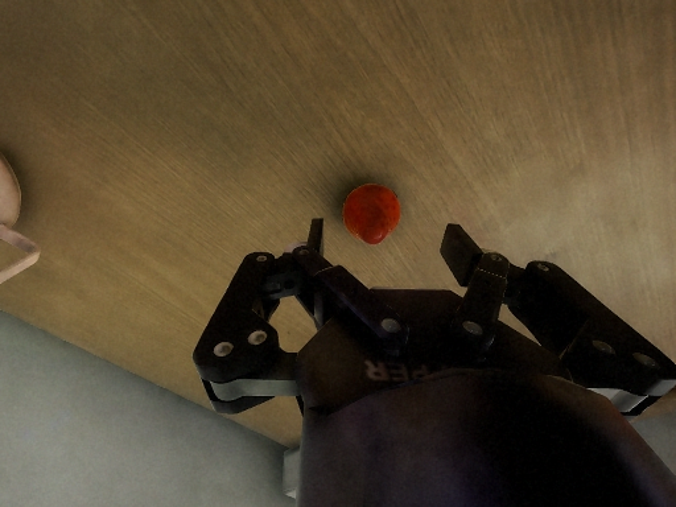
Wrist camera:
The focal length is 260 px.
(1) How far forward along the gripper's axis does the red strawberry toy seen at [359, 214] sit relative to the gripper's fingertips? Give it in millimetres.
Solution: 7 millimeters
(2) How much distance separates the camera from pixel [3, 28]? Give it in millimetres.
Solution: 152 millimeters
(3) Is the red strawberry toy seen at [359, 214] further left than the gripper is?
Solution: Yes
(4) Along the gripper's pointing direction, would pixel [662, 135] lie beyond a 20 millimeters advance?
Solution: Yes
